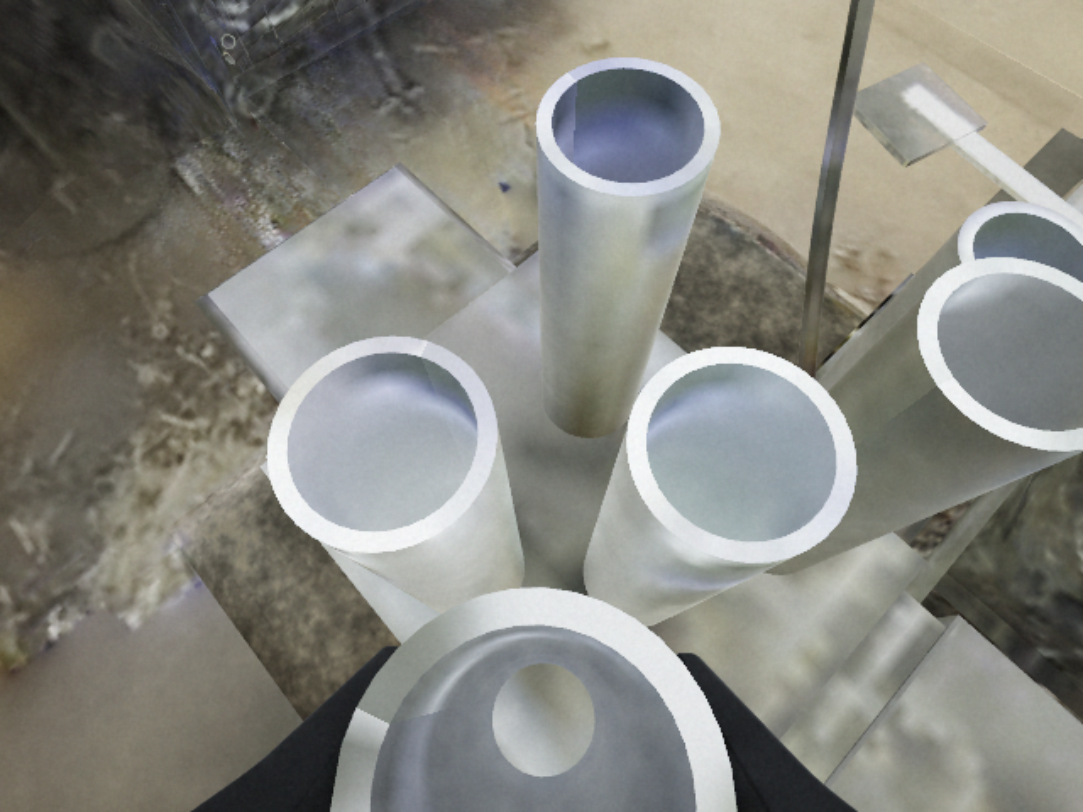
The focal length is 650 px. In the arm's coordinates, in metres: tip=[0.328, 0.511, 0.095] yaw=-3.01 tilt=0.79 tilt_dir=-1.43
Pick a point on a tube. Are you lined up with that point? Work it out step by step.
Tube: at (428, 511)
Going straight down, the gripper lands at: (544, 678)
Offset right in the picture ≈ -0.045 m
Offset up in the picture ≈ 0.057 m
Picture right, in the arm's axes = (cos(yaw), sin(yaw)) = (cos(-3.01), sin(-3.01)) = (-0.991, -0.131)
Picture up, in the arm's axes = (-sin(yaw), cos(yaw)) = (0.131, -0.991)
Move = offset right * picture right + offset up * picture up = -0.045 * (-0.991, -0.131) + 0.057 * (0.131, -0.991) = (0.052, -0.051) m
Target = tip + move = (0.328, 0.511) + (0.052, -0.051) = (0.380, 0.460) m
Length of the move = sqrt(0.052^2 + (-0.051)^2) = 0.073 m
Lined up (within 0.02 m)? 0.073 >= 0.02, so no
